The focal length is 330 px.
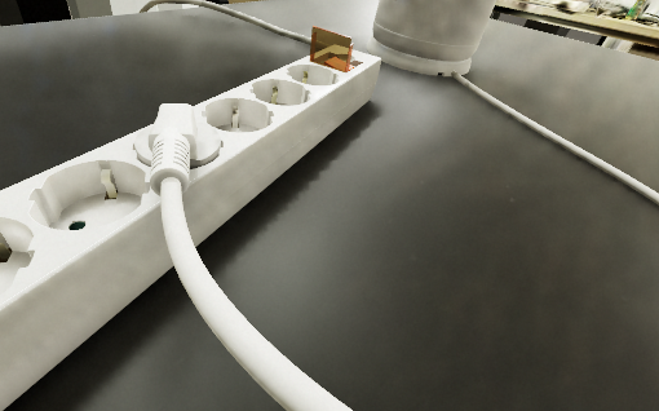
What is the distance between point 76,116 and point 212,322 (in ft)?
0.757

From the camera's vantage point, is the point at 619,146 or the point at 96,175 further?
the point at 619,146

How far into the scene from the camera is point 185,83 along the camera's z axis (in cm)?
27.9

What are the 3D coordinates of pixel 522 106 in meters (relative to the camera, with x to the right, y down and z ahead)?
(0.203, -0.107, 0.371)

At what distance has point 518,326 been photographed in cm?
15.9

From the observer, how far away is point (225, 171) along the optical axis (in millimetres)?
145

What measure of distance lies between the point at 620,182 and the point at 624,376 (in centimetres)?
18.5

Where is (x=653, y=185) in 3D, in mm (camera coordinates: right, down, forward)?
(249, -17, 284)

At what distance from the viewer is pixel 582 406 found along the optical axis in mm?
138

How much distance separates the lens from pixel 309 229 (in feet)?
0.582

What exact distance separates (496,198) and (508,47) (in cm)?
47.5

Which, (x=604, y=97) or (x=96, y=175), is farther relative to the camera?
(x=604, y=97)

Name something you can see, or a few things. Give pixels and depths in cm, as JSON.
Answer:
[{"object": "kettle power cable", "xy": [297, 390], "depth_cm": 5.5}, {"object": "extension cord cable", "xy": [247, 20], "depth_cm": 42.8}]

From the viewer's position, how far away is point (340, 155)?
236 millimetres

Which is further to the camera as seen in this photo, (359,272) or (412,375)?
(359,272)

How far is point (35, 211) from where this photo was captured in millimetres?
106

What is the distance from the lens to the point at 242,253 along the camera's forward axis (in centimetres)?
15.7

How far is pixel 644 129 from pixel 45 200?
1.671 ft
